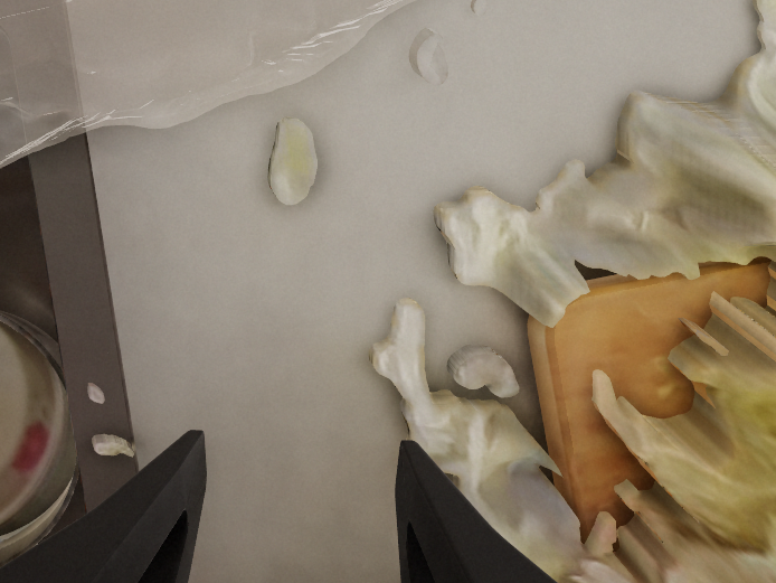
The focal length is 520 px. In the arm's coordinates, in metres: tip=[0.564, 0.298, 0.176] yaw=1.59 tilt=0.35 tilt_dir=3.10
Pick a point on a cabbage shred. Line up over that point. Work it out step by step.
Cabbage shred: pixel (290, 150)
Going straight down, the gripper lands at: (306, 355)
Offset right in the picture: about -0.010 m
Offset up in the picture: about 0.074 m
Picture right, in the arm's axes = (cos(yaw), sin(yaw)) = (cos(1.59), sin(1.59)) = (-0.019, 1.000)
Picture up, in the arm's axes = (-sin(yaw), cos(yaw)) = (-1.000, -0.019)
Move = offset right * picture right + offset up * picture up = -0.010 * (-0.019, 1.000) + 0.074 * (-1.000, -0.019) = (-0.074, -0.011) m
New position = tip + move = (0.564, 0.298) + (-0.074, -0.011) = (0.490, 0.287) m
Length of the move = sqrt((-0.074)^2 + (-0.011)^2) = 0.075 m
Lined up before the move (within 0.02 m)? 0.075 >= 0.02, so no
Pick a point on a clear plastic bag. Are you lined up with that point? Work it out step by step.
Clear plastic bag: pixel (93, 13)
Going straight down, the gripper lands at: (306, 355)
Offset right in the picture: about -0.072 m
Offset up in the picture: about 0.112 m
Picture right, in the arm's axes = (cos(yaw), sin(yaw)) = (cos(1.59), sin(1.59)) = (-0.019, 1.000)
Picture up, in the arm's axes = (-sin(yaw), cos(yaw)) = (-1.000, -0.019)
Move = offset right * picture right + offset up * picture up = -0.072 * (-0.019, 1.000) + 0.112 * (-1.000, -0.019) = (-0.111, -0.074) m
New position = tip + move = (0.564, 0.298) + (-0.111, -0.074) = (0.453, 0.224) m
Length of the move = sqrt((-0.111)^2 + (-0.074)^2) = 0.133 m
Lined up (within 0.02 m)? 0.133 >= 0.02, so no
